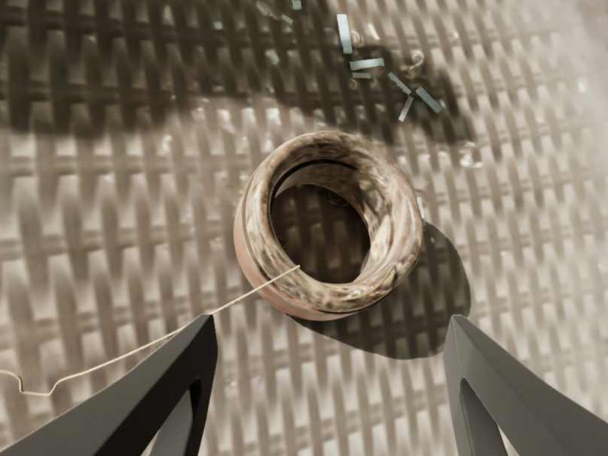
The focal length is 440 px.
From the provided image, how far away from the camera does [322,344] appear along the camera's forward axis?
0.268 meters

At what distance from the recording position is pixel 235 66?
29.6cm

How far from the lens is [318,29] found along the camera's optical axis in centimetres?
31.6

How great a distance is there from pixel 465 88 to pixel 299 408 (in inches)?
10.38

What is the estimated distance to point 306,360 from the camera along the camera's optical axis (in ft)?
0.858

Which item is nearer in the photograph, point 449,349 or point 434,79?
point 449,349

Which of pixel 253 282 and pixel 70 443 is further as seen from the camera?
pixel 253 282

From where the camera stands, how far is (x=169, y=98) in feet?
0.909

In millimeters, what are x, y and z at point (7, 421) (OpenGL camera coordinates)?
(-133, -87, -210)

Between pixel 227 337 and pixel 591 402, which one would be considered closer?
pixel 227 337

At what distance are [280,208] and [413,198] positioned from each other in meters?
0.089

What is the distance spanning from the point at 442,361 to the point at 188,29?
0.266 metres

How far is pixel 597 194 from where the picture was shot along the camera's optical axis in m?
0.325

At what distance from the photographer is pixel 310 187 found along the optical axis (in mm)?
300

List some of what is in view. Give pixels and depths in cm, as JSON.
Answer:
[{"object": "hollow brown ring", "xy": [341, 151], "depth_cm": 24.9}]

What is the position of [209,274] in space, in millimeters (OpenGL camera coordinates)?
(-55, -27, -263)

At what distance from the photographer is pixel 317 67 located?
0.315 meters

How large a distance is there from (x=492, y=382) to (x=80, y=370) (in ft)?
0.679
